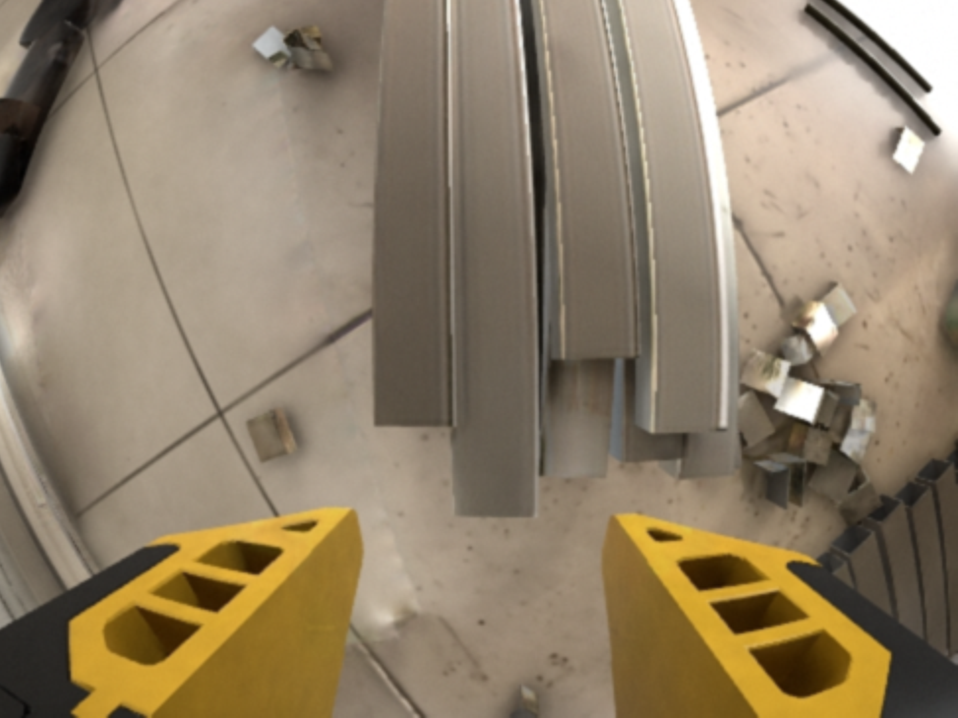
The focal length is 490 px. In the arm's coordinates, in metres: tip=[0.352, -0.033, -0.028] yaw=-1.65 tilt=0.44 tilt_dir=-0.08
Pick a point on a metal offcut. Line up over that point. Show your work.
Metal offcut: at (829, 477)
Where the gripper would land: (484, 482)
Error right in the image ≈ 0.201 m
Error up in the image ≈ -0.034 m
Image right, in the arm's axes = (cos(yaw), sin(yaw)) = (cos(-1.65), sin(-1.65)) = (-0.079, -0.997)
Image up, in the arm's axes = (-sin(yaw), cos(yaw)) = (0.997, -0.079)
Move = error right × image right + error up × image up = 0.201 × (-0.079, -0.997) + (-0.034) × (0.997, -0.079) = (-0.050, -0.198) m
New position = tip + move = (0.352, -0.033) + (-0.050, -0.198) = (0.302, -0.231) m
Length of the move = √((-0.050)² + (-0.198)²) = 0.204 m
Lined up before the move (within 0.02 m)? 0.204 ≥ 0.02, so no
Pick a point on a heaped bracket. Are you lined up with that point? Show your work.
Heaped bracket: at (837, 303)
Where the gripper would land: (484, 482)
Error right in the image ≈ 0.200 m
Error up in the image ≈ 0.065 m
Image right, in the arm's axes = (cos(yaw), sin(yaw)) = (cos(-1.65), sin(-1.65)) = (-0.079, -0.997)
Image up, in the arm's axes = (-sin(yaw), cos(yaw)) = (0.997, -0.079)
Move = error right × image right + error up × image up = 0.200 × (-0.079, -0.997) + 0.065 × (0.997, -0.079) = (0.049, -0.205) m
New position = tip + move = (0.352, -0.033) + (0.049, -0.205) = (0.401, -0.238) m
Length of the move = √(0.049² + (-0.205)²) = 0.211 m
Lined up (within 0.02 m)? 0.211 ≥ 0.02, so no
